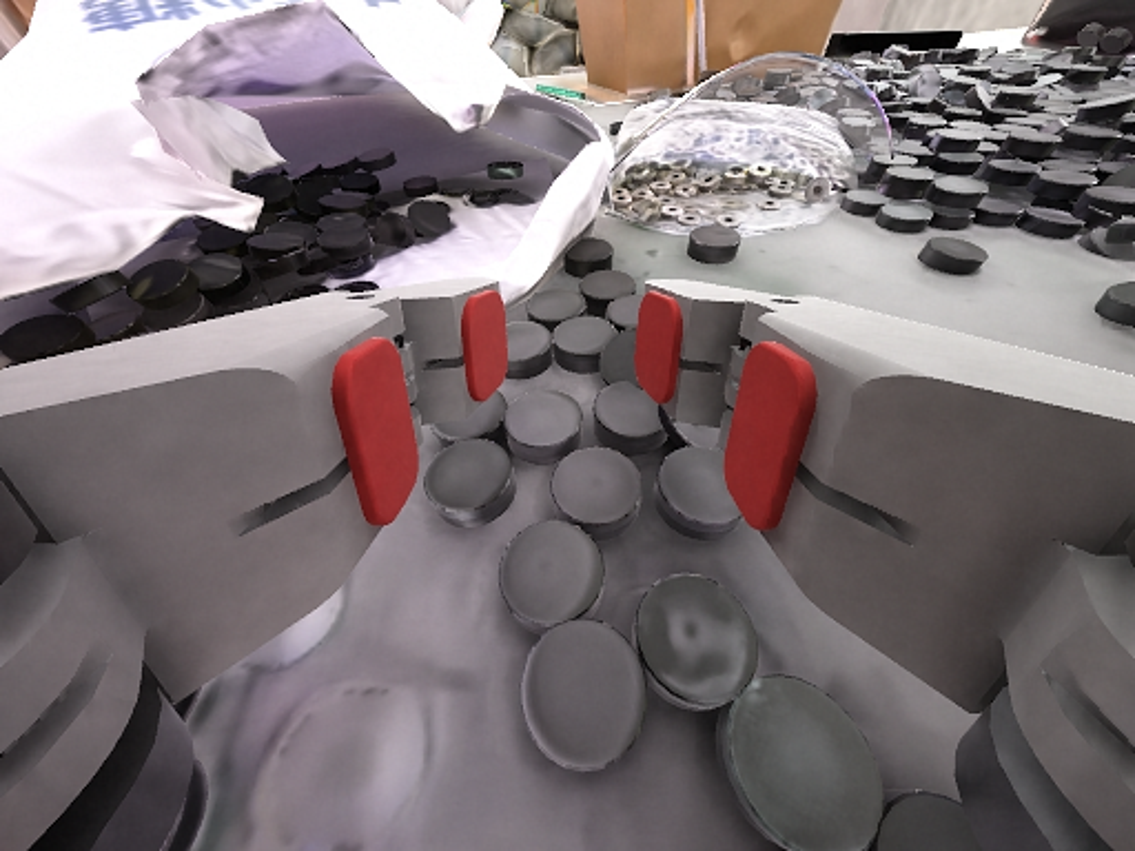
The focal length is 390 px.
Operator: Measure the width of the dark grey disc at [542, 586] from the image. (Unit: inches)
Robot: 1.4 in.
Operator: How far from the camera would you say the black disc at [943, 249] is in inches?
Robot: 10.0 in.
